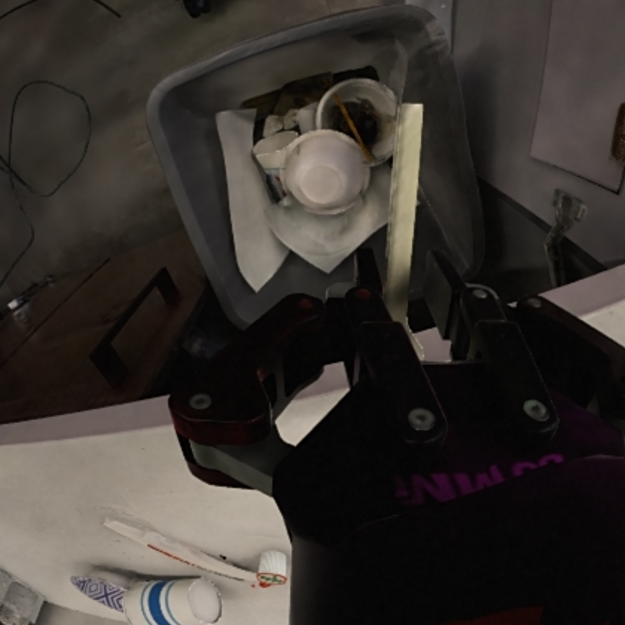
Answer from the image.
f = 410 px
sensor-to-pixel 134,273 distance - 794 mm
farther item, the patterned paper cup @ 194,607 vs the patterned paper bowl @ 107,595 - the patterned paper bowl
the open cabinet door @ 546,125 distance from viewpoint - 355 mm
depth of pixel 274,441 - 88 mm
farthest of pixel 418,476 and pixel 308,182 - pixel 308,182
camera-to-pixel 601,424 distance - 78 mm
